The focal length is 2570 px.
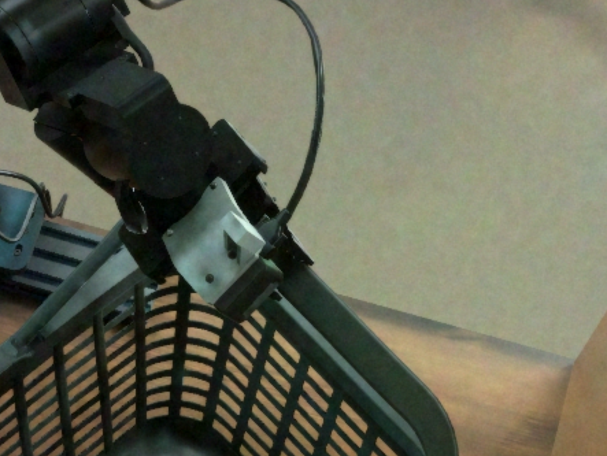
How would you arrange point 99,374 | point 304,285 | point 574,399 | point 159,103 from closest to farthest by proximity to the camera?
1. point 159,103
2. point 304,285
3. point 99,374
4. point 574,399

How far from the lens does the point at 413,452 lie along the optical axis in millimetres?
1715

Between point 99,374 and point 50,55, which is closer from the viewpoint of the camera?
point 50,55

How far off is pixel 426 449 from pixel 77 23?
35.3 cm

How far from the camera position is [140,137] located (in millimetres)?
1480

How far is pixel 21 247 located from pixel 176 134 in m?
0.545

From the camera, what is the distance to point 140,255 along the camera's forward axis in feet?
5.293

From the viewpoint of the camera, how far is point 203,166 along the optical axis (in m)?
1.506

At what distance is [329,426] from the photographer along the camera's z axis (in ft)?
5.877

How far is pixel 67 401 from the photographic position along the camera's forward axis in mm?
1818

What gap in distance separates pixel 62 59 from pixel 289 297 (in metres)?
0.241

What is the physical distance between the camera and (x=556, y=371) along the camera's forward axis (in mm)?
2044

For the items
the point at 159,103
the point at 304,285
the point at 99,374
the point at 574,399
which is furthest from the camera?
the point at 574,399

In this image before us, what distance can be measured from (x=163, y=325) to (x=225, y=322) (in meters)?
0.046

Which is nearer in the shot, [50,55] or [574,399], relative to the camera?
[50,55]

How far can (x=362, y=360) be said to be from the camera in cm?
164.7

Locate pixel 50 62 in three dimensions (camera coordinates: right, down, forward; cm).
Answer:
(-15.0, -9.8, 152.1)

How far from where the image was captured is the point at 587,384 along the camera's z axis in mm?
1934

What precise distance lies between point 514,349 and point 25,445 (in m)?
0.437

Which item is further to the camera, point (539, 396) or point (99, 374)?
point (539, 396)

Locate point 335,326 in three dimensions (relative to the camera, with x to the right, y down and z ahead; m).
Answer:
(0.020, 0.064, 1.655)

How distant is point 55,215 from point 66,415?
253mm

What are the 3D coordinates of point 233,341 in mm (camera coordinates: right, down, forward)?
(-50, 81, 1833)
